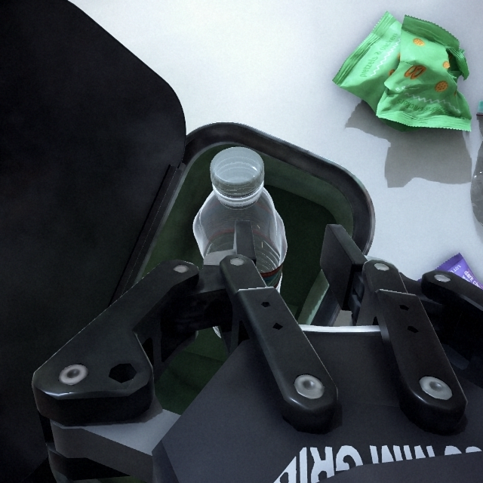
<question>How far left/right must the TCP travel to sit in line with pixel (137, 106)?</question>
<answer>66 mm to the left</answer>
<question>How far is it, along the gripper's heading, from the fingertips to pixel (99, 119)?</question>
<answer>10 mm</answer>
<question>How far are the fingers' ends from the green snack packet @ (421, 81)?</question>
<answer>279 mm</answer>
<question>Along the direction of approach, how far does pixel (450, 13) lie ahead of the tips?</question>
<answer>281 mm</answer>
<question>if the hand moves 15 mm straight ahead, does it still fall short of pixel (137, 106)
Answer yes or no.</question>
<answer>Yes</answer>
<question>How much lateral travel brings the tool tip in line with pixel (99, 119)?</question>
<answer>80 mm to the left</answer>
